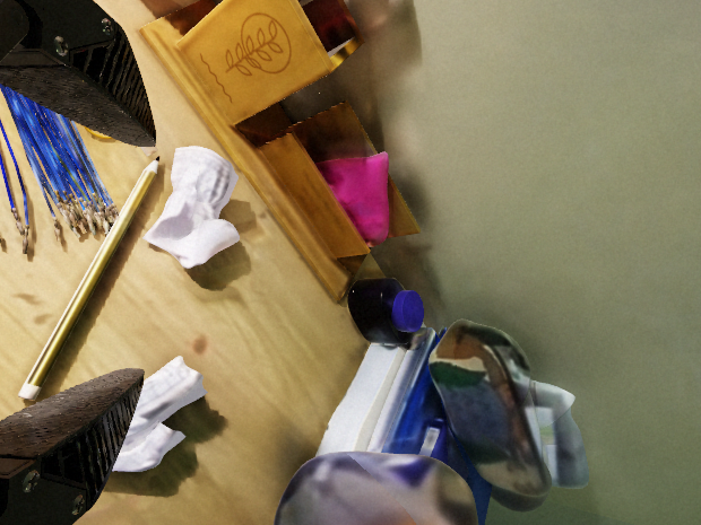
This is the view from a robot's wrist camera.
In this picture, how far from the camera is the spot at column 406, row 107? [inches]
12.8
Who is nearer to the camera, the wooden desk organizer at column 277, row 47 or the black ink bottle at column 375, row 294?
wooden desk organizer
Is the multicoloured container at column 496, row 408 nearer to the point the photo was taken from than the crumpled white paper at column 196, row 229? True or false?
False.
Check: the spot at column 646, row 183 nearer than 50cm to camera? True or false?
True.
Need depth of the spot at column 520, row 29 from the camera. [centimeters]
25.6
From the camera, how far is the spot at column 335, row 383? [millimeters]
404
